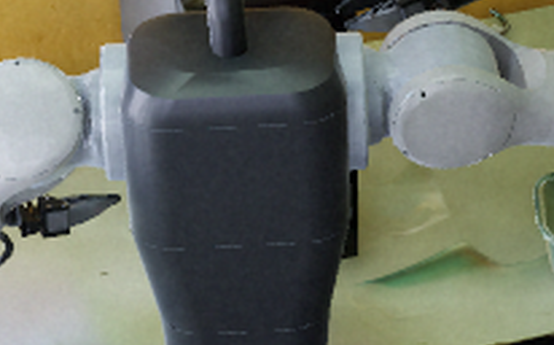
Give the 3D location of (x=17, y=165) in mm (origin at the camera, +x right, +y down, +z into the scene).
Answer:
(-242, -6, 2425)

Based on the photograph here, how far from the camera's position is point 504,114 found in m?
2.466

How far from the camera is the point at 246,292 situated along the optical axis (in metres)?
2.504

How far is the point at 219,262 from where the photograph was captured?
247.8 centimetres

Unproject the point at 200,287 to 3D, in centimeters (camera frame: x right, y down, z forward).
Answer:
(-7.3, 10.9, 249.7)

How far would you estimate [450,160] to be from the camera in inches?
98.12

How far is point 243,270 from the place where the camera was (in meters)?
2.486

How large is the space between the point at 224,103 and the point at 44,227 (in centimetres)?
42.3

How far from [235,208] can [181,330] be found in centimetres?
16.5

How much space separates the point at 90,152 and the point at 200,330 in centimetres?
21.2

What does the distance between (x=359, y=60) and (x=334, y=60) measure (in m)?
0.032

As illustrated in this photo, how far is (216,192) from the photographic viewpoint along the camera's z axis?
242.9 cm

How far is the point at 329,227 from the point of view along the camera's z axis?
8.087 ft

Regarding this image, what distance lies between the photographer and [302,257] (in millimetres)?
2477

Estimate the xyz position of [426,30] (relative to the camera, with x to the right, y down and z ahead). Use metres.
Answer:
(0.142, -0.134, 2.494)

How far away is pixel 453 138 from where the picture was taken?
8.106 ft

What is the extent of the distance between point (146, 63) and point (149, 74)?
17 mm

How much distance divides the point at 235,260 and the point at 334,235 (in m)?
0.097
